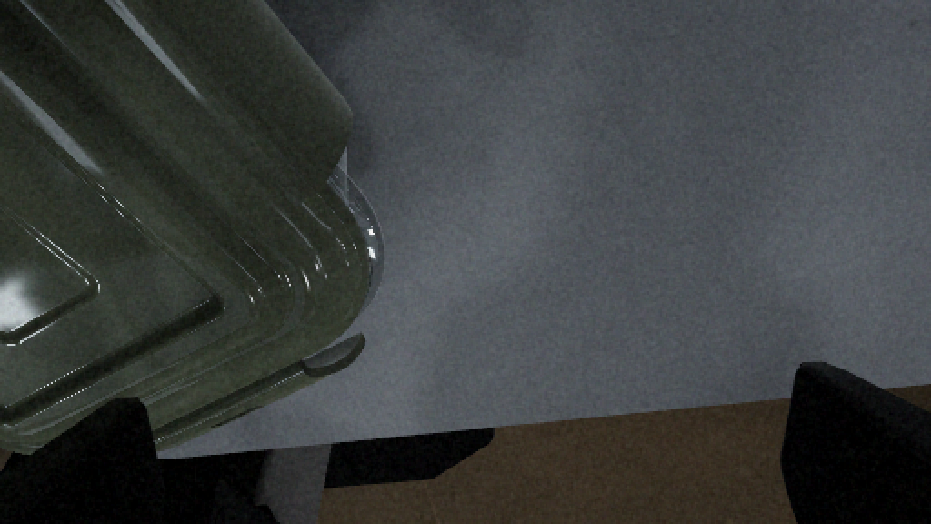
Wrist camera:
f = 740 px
I need to move sideways to line up with pixel (439, 213), and the move is 0.4cm left.
Seen from the gripper's frame, the fingertips reach pixel (640, 100) by moving 4.0cm right, 4.4cm up and 5.8cm forward.
Right now, pixel (453, 170) is 7.1cm from the gripper tips.
The forward distance from the fingertips along the approach axis to pixel (439, 213) is 7.0cm.
Judging by the wrist camera, the tool tip reaches alignment with pixel (439, 213) by moving up.
